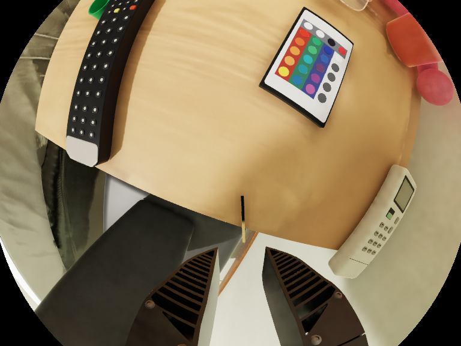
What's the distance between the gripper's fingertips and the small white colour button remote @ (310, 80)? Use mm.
129 mm.
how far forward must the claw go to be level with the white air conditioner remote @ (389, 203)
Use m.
0.029 m.
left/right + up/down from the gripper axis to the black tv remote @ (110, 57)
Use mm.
Left: 95 mm / up: 136 mm.
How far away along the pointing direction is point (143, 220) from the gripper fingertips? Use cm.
23.2 cm.
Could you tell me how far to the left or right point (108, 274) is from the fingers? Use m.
Left: 0.194 m.
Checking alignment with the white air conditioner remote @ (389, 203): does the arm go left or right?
Right.
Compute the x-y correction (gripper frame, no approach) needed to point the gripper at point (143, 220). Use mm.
Left: 206 mm / down: 107 mm.
